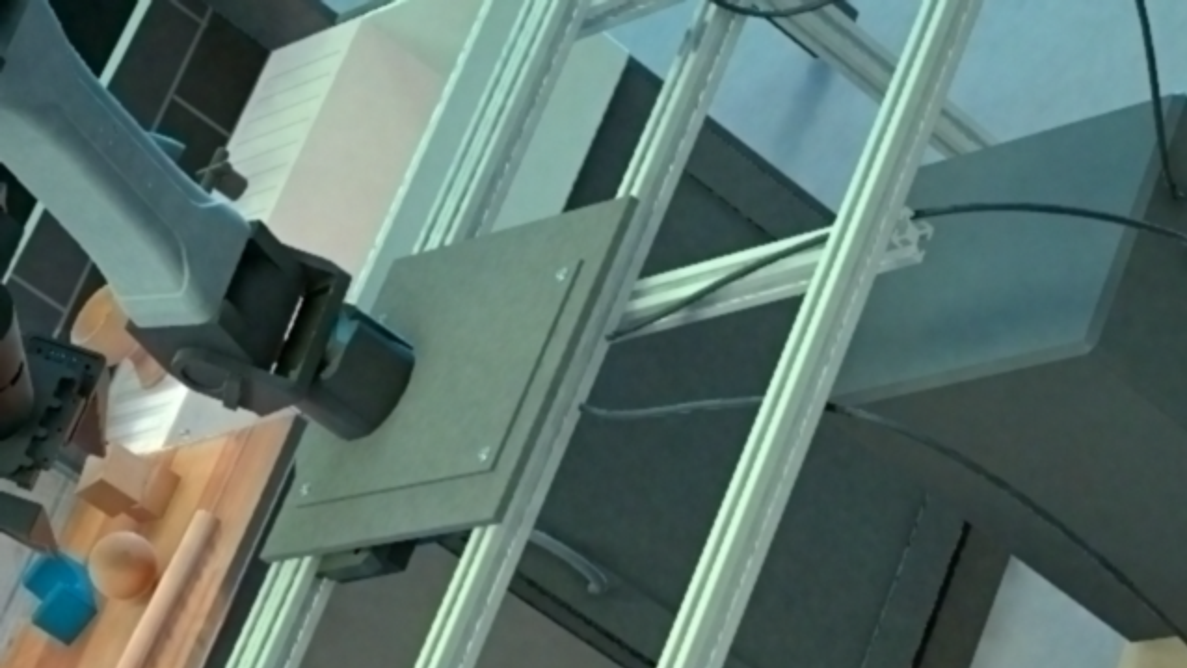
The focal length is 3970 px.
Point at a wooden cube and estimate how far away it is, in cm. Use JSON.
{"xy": [125, 469], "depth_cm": 242.0}
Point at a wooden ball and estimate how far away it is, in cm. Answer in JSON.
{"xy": [131, 572], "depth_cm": 235.6}
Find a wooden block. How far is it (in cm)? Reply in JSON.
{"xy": [155, 492], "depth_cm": 242.1}
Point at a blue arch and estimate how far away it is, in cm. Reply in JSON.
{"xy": [67, 601], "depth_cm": 241.1}
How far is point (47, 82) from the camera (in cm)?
192.2
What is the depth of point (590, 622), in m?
2.49
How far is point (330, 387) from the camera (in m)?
2.06
